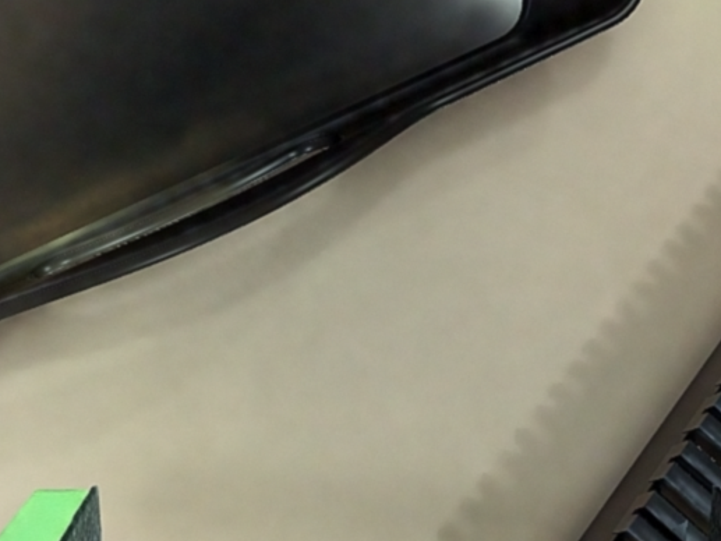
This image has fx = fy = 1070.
What's the camera depth reading for the surface at <207, 540> (inches)? Roughly is fine. Say it as you would aloud.
Answer: Nine inches
Say whether the surface at <328, 268> is located less than 20 inches from the camera that shot this.
Answer: Yes
By how much does the camera's distance to the surface at <720, 219> exceed its distance to the surface at <371, 533> (inches)? Roughly is fine. Say it as you would aloud.
Answer: Two inches
Which is further into the scene, the surface at <314, 177> or the surface at <525, 278>?
Answer: The surface at <525, 278>
